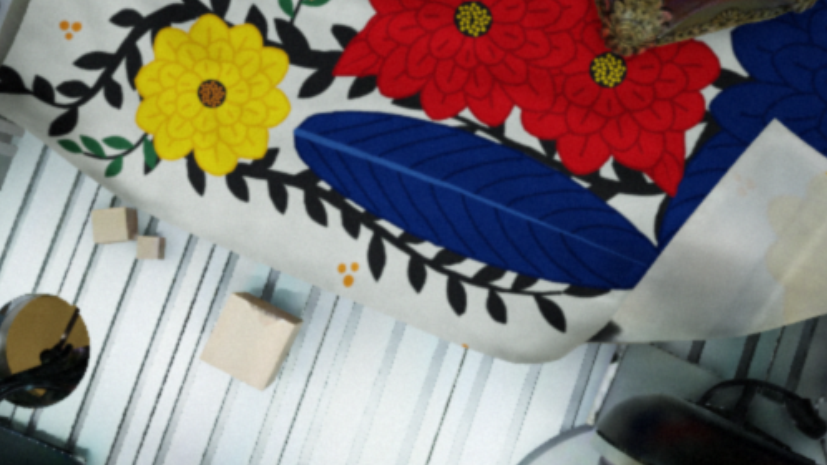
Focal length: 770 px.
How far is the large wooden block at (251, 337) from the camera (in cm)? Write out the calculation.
Physical size ~ 6.9 cm
Endpoints: (232, 376), (269, 304)
Size in pixels = sqrt((269 - 232)**2 + (376 - 304)**2) = 81 px
Distance = focal length * physical size / size in pixels = 770 * 6.9 / 81 = 65.6 cm
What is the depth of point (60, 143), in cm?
67.3
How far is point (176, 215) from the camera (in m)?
0.688
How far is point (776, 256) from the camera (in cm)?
63.2
